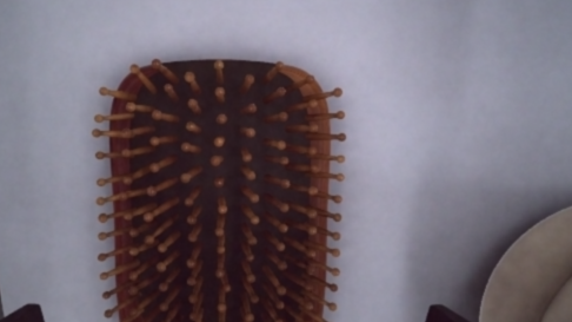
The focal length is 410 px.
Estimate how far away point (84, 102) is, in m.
0.164
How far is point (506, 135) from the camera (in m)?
0.172
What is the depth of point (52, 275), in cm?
17.8
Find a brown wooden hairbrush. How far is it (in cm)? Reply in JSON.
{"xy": [207, 311], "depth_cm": 15.6}
